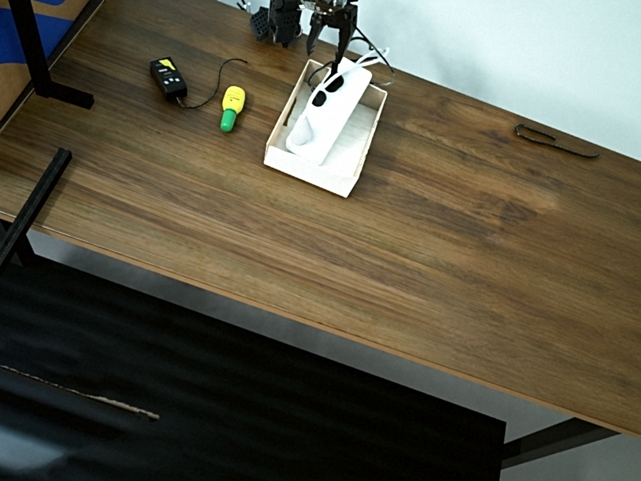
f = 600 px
What's the distance to the adapter located at (163, 77) from the camera position in inches? -> 44.0 inches.
Give the depth of the white plug located at (305, 129) relative to the camera. Use inches. -> 42.5 inches.
depth from camera for the yellow bottle located at (236, 99)
Use inches. -> 44.8 inches.
Estimate the camera's range to the surface at (7, 466). Use inches. -> 41.8 inches.
Which one is farther, camera-wise: the surface at (380, 257) or the surface at (394, 94)? -> The surface at (394, 94).
